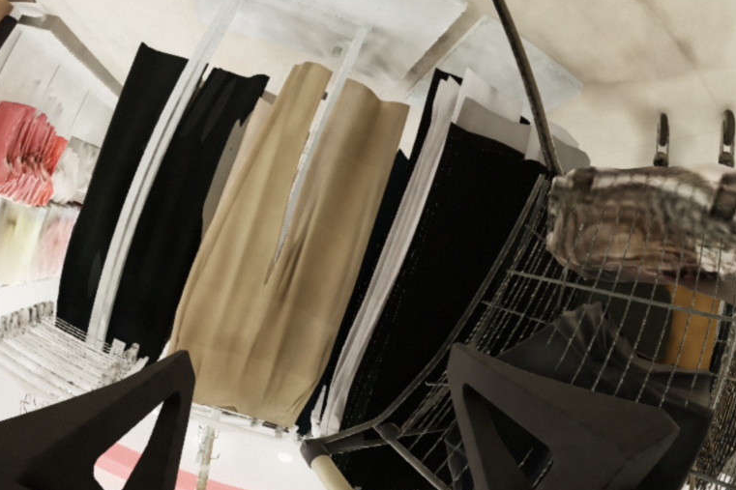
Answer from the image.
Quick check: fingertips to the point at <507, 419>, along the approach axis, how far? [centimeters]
13.0 cm
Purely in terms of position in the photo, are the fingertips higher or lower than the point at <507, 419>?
higher
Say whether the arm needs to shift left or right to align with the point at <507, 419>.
right
